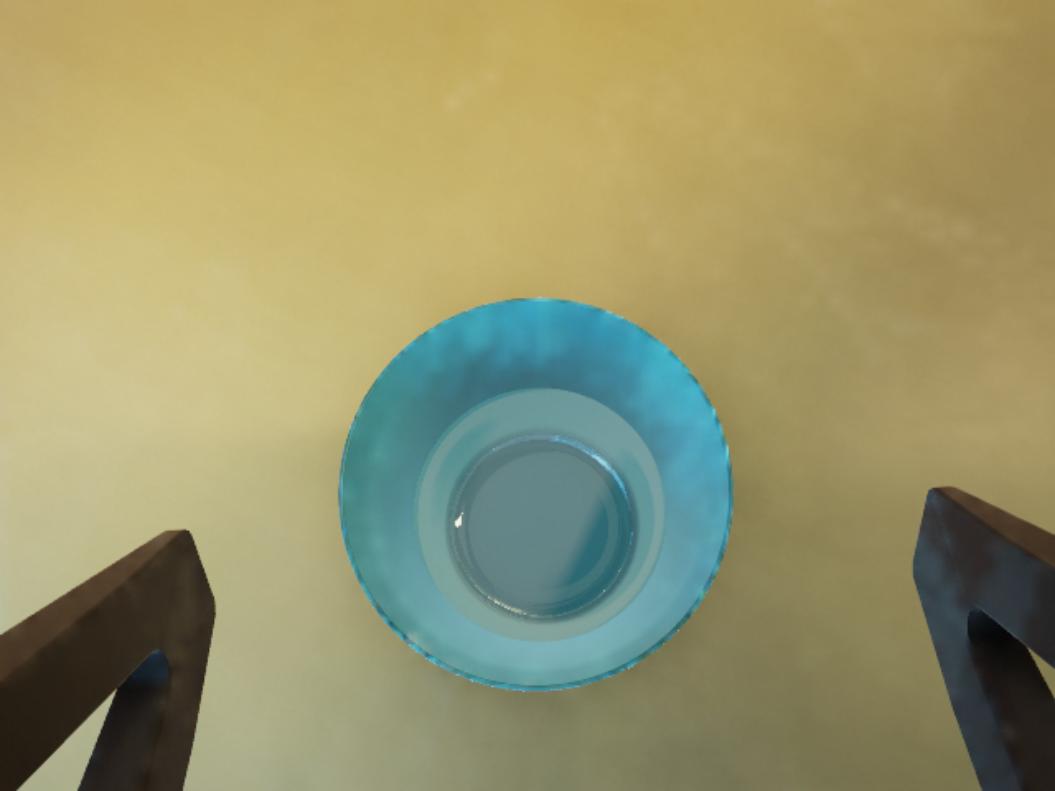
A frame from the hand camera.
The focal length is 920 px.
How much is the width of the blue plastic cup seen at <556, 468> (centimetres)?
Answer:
7.7 cm
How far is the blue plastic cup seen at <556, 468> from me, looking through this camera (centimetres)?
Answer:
22.1 cm
